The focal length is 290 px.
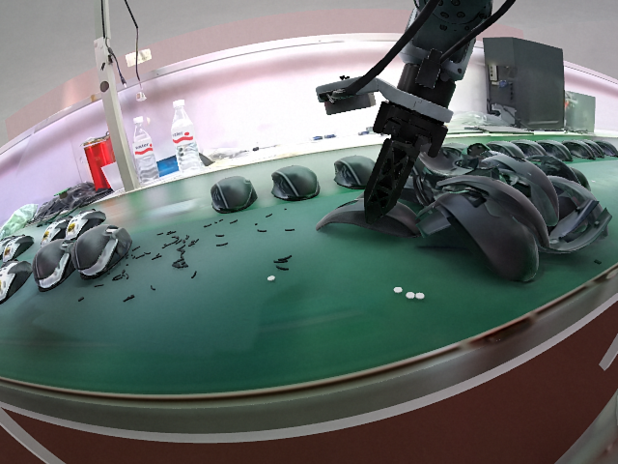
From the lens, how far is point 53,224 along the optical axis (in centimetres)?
44.4

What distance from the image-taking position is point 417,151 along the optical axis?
7.77 inches

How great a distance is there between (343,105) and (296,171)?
198mm

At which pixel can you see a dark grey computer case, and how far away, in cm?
(542, 77), 83.9 cm

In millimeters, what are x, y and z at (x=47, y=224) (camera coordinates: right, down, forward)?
(-796, -22, 621)

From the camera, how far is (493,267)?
7.12 inches

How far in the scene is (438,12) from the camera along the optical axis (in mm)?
143

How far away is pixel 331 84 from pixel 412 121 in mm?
75

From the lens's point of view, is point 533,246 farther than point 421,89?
No

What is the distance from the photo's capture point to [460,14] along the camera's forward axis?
0.439 ft

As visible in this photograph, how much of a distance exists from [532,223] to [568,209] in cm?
10.8

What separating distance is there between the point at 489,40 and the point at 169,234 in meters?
1.39

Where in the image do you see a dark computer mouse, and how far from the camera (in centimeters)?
(230, 194), 40.6 centimeters

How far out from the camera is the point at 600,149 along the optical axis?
0.47m

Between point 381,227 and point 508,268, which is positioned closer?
point 508,268

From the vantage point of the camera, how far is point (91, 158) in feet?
2.59

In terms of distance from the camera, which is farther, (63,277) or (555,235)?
(63,277)

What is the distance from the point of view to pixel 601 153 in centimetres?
46.8

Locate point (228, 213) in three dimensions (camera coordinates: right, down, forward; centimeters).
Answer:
(-11.6, -2.7, 40.1)

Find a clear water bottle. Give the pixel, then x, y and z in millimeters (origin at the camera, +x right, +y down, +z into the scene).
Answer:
(190, 157), at (-332, -210, 742)
